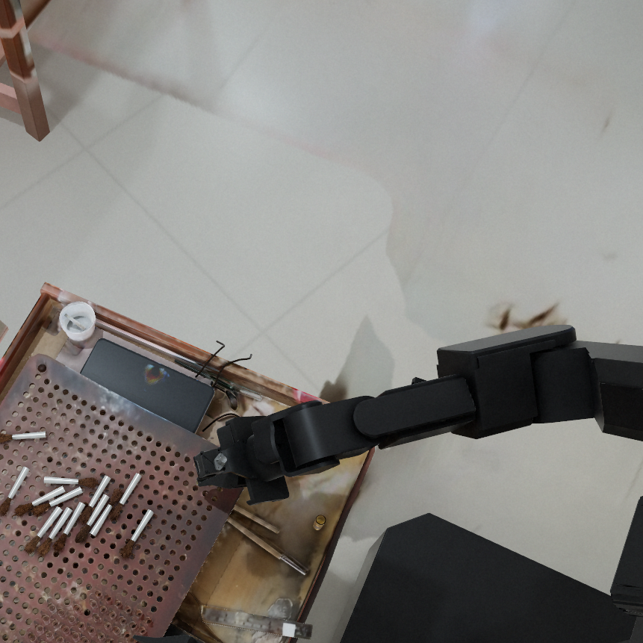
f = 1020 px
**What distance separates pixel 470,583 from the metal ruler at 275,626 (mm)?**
715 mm.

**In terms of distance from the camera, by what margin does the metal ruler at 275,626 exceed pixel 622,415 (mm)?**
204 mm.

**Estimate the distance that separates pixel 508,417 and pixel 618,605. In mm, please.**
445 mm.

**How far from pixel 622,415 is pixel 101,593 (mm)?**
633 mm.

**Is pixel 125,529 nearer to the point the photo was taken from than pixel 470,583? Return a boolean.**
True

